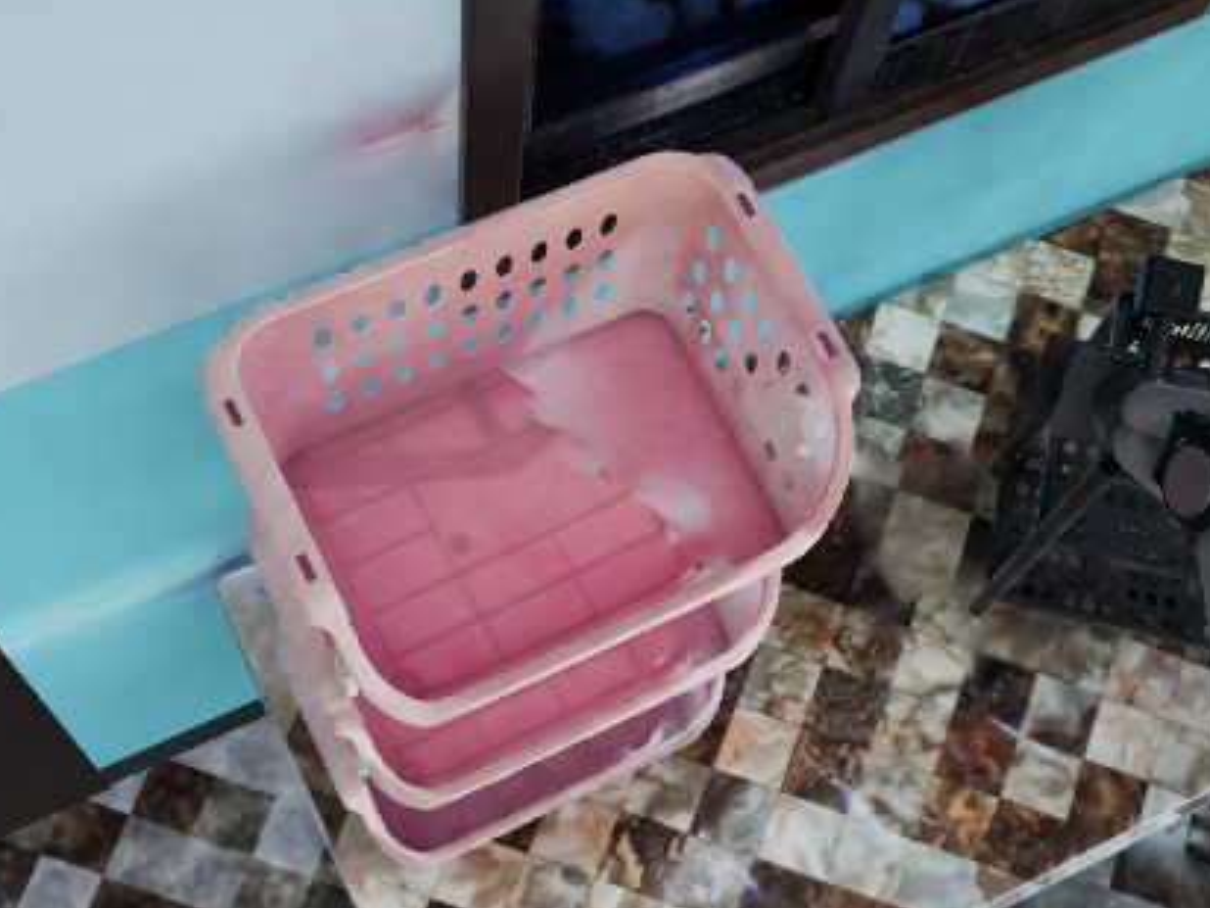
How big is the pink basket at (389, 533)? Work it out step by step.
Physical size ≈ 35.3 cm
Edge pixels: (273, 550), (819, 300)
Size in pixels = √((819 - 273)² + (550 - 300)²) = 601 px
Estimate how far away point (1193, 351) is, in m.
1.482
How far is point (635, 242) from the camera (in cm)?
117.2
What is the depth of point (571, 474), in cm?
121.1
